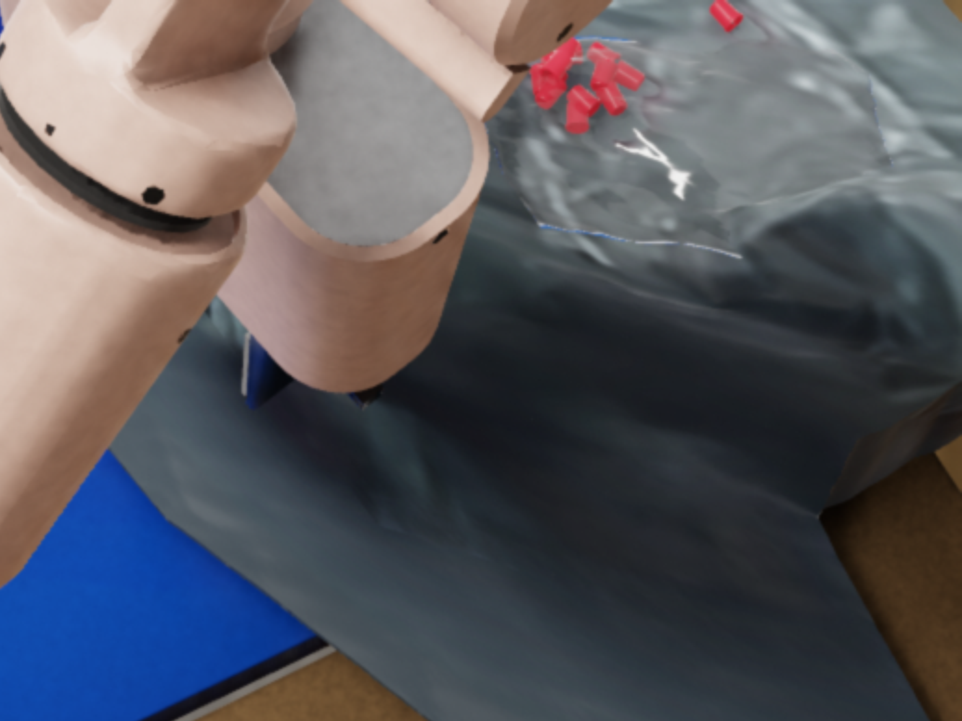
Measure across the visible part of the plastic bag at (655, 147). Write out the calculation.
Physical size: about 13.4 cm
Edges: (494, 147), (885, 147)
Size in pixels = 885 - 494 = 391 px
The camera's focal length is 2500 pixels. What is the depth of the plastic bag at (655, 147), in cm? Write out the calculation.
Depth = focal length * physical size / size in pixels = 2500 * 13.4 / 391 = 85.7 cm
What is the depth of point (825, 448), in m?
0.782
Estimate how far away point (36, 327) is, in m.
0.464
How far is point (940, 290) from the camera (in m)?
0.814
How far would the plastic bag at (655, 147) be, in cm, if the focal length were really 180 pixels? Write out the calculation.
Depth = focal length * physical size / size in pixels = 180 * 13.4 / 391 = 6.2 cm
